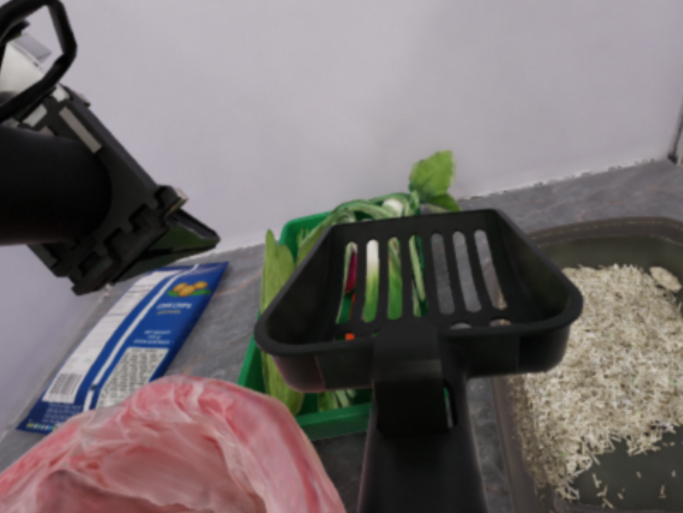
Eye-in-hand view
- Work out how far the black litter scoop at [421, 452] is from the camera's viewpoint. Give it in centimeters.
- 6.5 centimetres.
- Is the point at [95, 122] or is the green leaf sprig at [433, 181] the farther one from the camera?
- The green leaf sprig at [433, 181].
- closest to cam between the point at [115, 332] and the point at [41, 509]?
- The point at [41, 509].
- Between the green leaf sprig at [433, 181] and the black litter scoop at [421, 452], how far is it in centimeters?
- 54.7 centimetres.
- What distance is there between the point at [35, 211] and the point at [41, 509] in centimeters?
- 19.4 centimetres.
